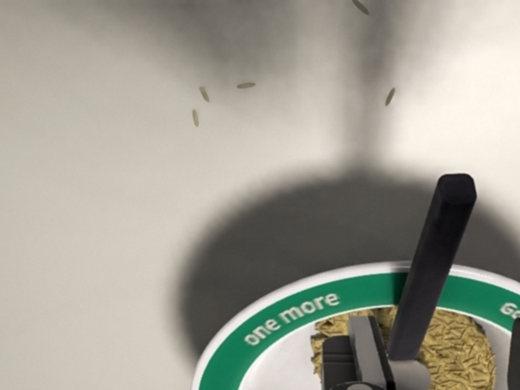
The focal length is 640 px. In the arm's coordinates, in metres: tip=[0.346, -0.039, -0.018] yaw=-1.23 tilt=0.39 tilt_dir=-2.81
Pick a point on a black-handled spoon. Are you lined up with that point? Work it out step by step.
Black-handled spoon: pixel (413, 303)
Where the gripper would land: (426, 274)
Gap right in the picture ≈ -0.001 m
Gap up in the picture ≈ -0.019 m
Picture right, in the arm's axes = (cos(yaw), sin(yaw)) = (cos(-1.23), sin(-1.23)) = (0.334, -0.942)
Picture up, in the arm's axes = (-sin(yaw), cos(yaw)) = (0.942, 0.334)
Move = gap right × picture right + gap up × picture up = -0.001 × (0.334, -0.942) + (-0.019) × (0.942, 0.334) = (-0.018, -0.005) m
Goal = tip + move = (0.346, -0.039) + (-0.018, -0.005) = (0.328, -0.044) m
Length of the move = √((-0.018)² + (-0.005)²) = 0.019 m
Lined up (within 0.02 m)? 0.019 < 0.02, so yes
